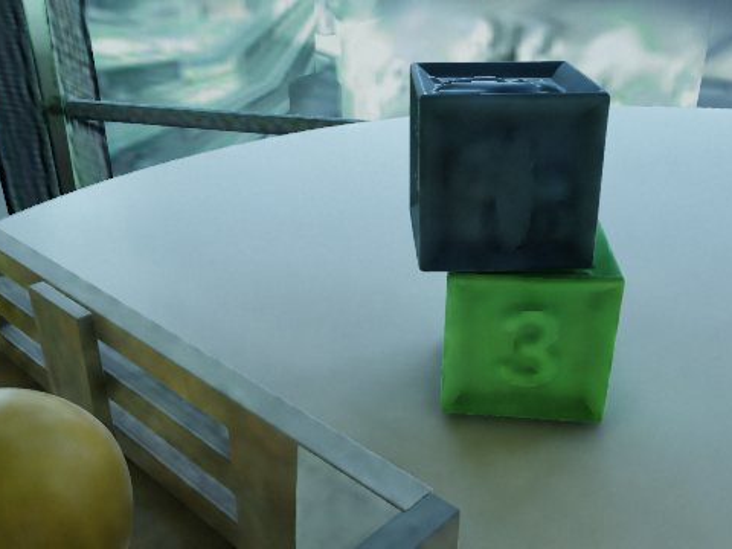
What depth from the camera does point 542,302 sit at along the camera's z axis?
0.241m

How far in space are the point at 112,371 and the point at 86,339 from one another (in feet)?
0.046

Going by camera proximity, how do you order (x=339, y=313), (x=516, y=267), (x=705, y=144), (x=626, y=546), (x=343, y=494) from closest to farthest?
(x=343, y=494) < (x=626, y=546) < (x=516, y=267) < (x=339, y=313) < (x=705, y=144)

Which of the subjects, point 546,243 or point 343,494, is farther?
point 546,243

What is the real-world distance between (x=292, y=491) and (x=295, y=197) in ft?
1.003

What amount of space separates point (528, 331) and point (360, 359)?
0.074 metres

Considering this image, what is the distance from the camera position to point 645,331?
313 millimetres

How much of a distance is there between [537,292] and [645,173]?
0.299 metres

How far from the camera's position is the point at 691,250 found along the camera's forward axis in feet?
1.265

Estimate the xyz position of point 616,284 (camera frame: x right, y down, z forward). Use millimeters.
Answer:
(77, 3, 232)

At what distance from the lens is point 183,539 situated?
8.06 inches

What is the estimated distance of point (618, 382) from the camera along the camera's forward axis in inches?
11.01

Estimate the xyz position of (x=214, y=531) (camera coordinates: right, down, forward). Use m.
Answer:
(-0.041, 0.070, 0.207)

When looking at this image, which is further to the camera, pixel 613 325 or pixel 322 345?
pixel 322 345

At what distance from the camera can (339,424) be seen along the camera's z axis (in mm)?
258

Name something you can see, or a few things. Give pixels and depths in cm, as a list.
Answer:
- blue block [536, 148]: 22.2 cm

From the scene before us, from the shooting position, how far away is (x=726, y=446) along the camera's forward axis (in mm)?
246

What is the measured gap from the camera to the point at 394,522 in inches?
5.60
